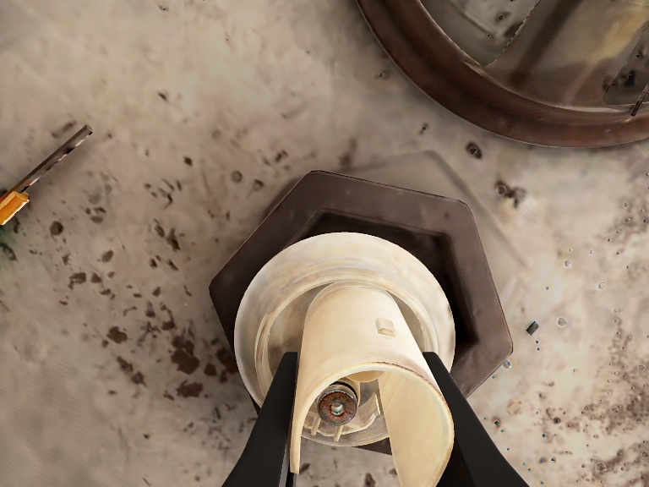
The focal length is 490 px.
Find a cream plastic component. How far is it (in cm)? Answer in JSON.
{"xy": [356, 334], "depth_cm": 10.5}
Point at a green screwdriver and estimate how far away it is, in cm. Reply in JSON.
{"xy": [8, 199], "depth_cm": 20.3}
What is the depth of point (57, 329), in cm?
22.5
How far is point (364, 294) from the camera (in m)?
0.134
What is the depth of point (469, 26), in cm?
20.2
